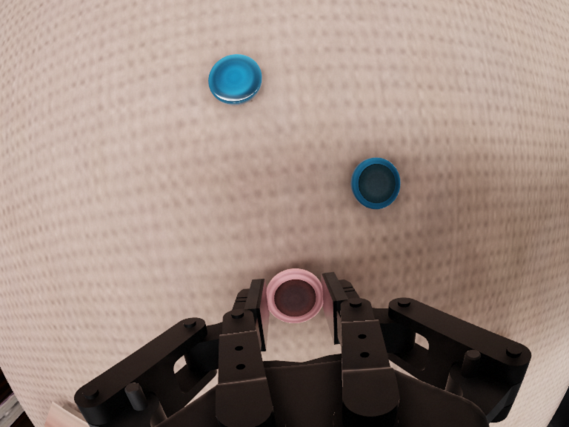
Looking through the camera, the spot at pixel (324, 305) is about 0.143 meters away.
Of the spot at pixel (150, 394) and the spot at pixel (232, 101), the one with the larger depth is the spot at pixel (232, 101).
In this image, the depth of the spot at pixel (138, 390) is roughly 0.064 meters.
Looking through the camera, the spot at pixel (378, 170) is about 0.154 meters away.
